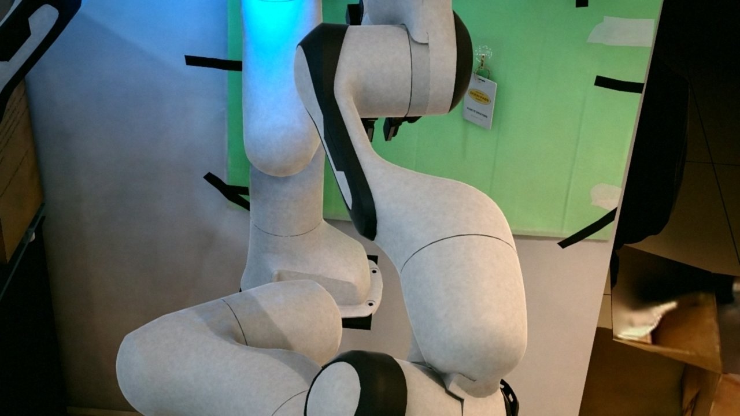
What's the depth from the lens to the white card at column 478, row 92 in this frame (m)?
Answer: Roughly 1.90 m
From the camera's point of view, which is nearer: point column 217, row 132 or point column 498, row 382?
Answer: Point column 498, row 382
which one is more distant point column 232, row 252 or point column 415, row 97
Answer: Point column 232, row 252
